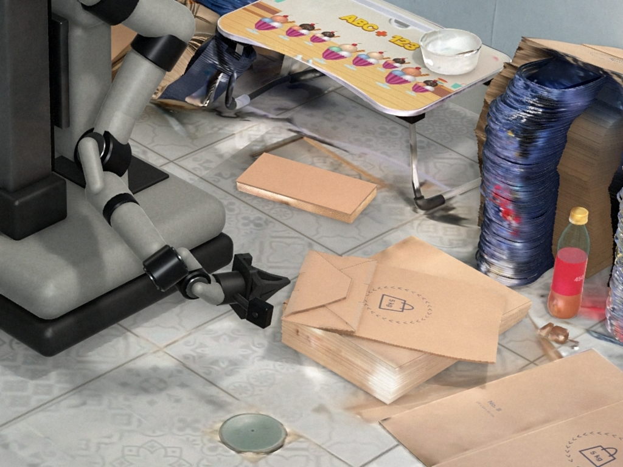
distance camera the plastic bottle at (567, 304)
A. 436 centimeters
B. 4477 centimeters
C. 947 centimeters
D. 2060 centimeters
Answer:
A
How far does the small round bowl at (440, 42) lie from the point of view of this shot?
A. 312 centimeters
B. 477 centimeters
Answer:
B
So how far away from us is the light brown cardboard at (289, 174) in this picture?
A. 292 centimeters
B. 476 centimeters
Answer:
B
